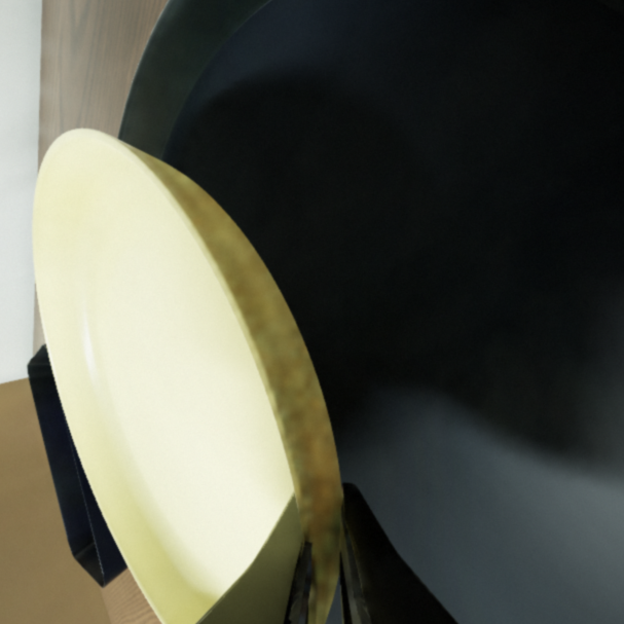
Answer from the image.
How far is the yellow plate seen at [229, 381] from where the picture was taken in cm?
Approximately 10.9 centimetres

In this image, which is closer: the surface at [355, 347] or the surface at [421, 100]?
The surface at [421, 100]

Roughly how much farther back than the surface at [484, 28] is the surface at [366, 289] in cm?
Approximately 4.0 centimetres

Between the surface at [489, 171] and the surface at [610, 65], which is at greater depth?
The surface at [489, 171]

